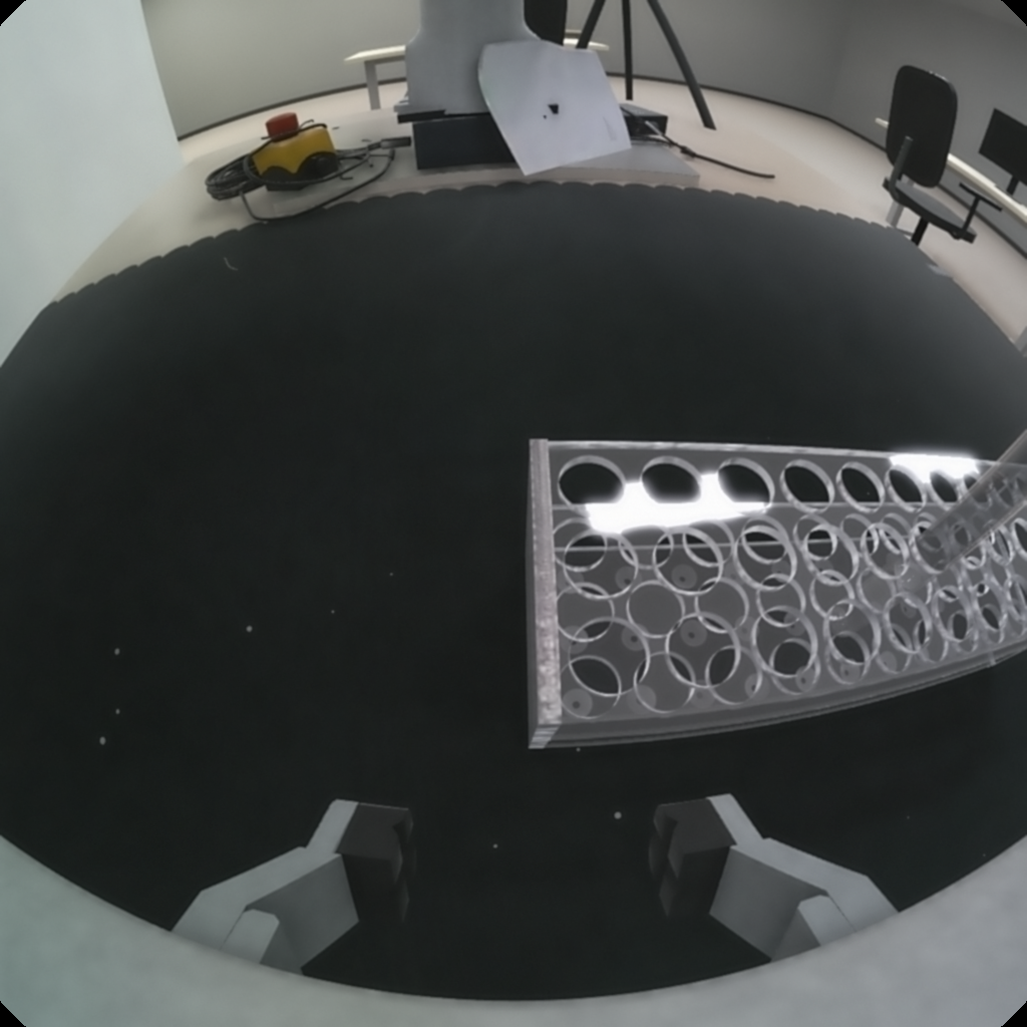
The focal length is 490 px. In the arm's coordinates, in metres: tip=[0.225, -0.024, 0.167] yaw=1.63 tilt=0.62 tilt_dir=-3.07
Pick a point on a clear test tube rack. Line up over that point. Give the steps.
Clear test tube rack: at (637, 652)
Spot straight below the gripper: (526, 812)
Offset right in the image: about 0.034 m
Offset up in the image: about 0.050 m
Image right, in the arm's axes = (cos(yaw), sin(yaw)) = (cos(1.63), sin(1.63)) = (-0.059, 0.998)
Image up, in the arm's axes = (-sin(yaw), cos(yaw)) = (-0.998, -0.059)
Move = offset right * image right + offset up * image up = 0.034 * (-0.059, 0.998) + 0.050 * (-0.998, -0.059) = (-0.052, 0.031) m
Target = tip + move = (0.225, -0.024) + (-0.052, 0.031) = (0.173, 0.007) m
Length of the move = sqrt((-0.052)^2 + 0.031^2) = 0.061 m
Lined up before moving (within 0.02 m)? 0.061 >= 0.02, so no
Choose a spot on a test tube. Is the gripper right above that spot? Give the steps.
Test tube: at (988, 511)
Spot straight below the gripper: (526, 812)
Offset right in the image: about 0.131 m
Offset up in the image: about 0.059 m
Image right, in the arm's axes = (cos(yaw), sin(yaw)) = (cos(1.63), sin(1.63)) = (-0.059, 0.998)
Image up, in the arm's axes = (-sin(yaw), cos(yaw)) = (-0.998, -0.059)
Move = offset right * image right + offset up * image up = 0.131 * (-0.059, 0.998) + 0.059 * (-0.998, -0.059) = (-0.067, 0.127) m
Target = tip + move = (0.225, -0.024) + (-0.067, 0.127) = (0.158, 0.103) m
Length of the move = sqrt((-0.067)^2 + 0.127^2) = 0.144 m
Lined up (within 0.02 m)? 0.144 >= 0.02, so no
